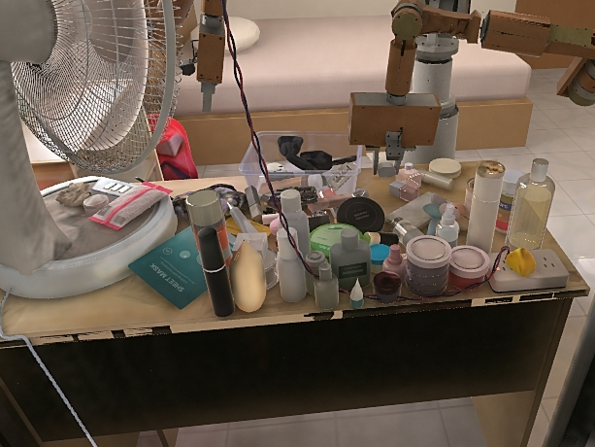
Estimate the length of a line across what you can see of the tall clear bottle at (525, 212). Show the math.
Physical size: about 6.2 cm
Edge pixels: (511, 210), (548, 217)
Size in pixels = sqrt((548 - 511)^2 + (217 - 210)^2) = 38 px
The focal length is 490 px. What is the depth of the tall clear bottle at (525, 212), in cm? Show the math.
Depth = focal length * physical size / size in pixels = 490 * 6.2 / 38 = 79.9 cm
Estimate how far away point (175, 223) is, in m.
0.952
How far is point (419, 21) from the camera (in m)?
0.749
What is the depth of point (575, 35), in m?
0.760
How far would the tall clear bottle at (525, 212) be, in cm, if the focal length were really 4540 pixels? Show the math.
Depth = focal length * physical size / size in pixels = 4540 * 6.2 / 38 = 740.7 cm
